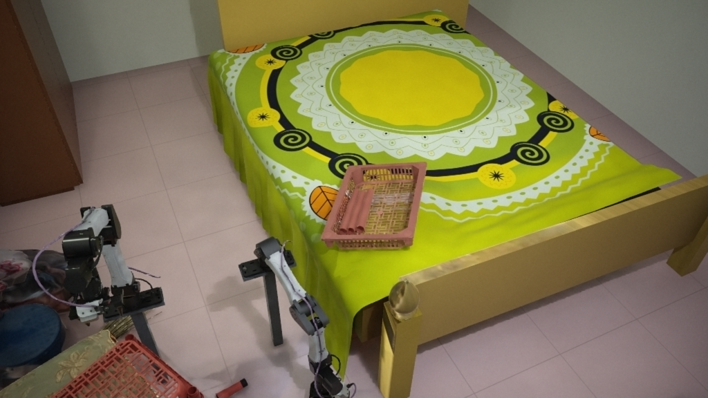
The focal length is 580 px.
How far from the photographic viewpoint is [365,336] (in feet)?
7.562

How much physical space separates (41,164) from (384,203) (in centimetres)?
193.7

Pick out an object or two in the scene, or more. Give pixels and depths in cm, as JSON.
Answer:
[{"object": "pinkish red lattice basket", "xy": [420, 175], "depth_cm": 241.3}, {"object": "pinkish red tube", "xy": [354, 223], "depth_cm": 229.7}, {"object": "red lattice rack", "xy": [187, 389], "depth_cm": 181.8}]

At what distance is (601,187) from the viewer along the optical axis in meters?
2.508

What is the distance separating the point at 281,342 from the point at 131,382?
2.667ft

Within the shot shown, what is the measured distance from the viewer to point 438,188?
2531 millimetres

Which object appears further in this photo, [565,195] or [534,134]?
[534,134]

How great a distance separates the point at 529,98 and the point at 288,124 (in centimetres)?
131.8

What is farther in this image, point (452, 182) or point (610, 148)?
point (610, 148)

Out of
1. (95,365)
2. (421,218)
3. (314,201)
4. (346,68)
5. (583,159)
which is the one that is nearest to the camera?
(95,365)

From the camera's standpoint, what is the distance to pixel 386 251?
219.5 cm

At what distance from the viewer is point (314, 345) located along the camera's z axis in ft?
6.869

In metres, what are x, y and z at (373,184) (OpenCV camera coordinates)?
(0.088, -0.067, 2.577)

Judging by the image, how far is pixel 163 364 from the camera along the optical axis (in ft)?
6.175

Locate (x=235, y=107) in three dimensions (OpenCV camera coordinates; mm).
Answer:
(-641, -495, 3112)

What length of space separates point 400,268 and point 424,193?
432mm

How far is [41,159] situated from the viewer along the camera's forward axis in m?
3.079

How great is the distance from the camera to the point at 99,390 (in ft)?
5.664
